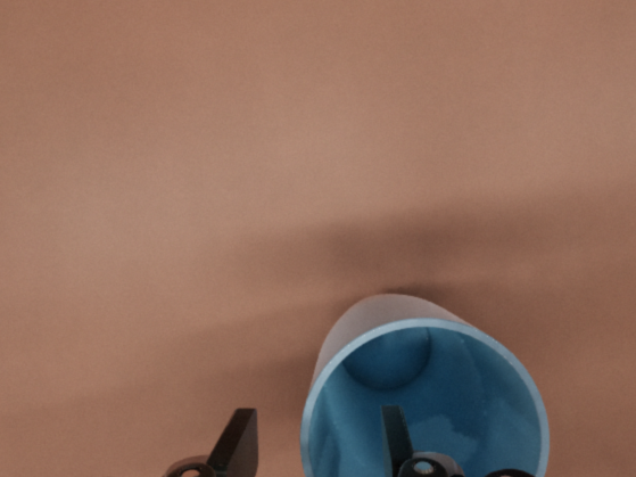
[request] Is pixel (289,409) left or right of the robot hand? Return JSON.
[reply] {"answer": "left"}
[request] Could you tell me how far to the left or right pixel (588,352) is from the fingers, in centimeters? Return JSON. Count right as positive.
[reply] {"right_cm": 14.5}
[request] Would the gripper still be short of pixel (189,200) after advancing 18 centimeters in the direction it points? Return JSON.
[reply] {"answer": false}
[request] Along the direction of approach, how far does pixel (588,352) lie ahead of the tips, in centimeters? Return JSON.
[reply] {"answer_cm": 9.4}
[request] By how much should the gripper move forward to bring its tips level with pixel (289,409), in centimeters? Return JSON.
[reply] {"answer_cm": 8.8}
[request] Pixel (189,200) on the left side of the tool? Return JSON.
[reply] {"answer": true}
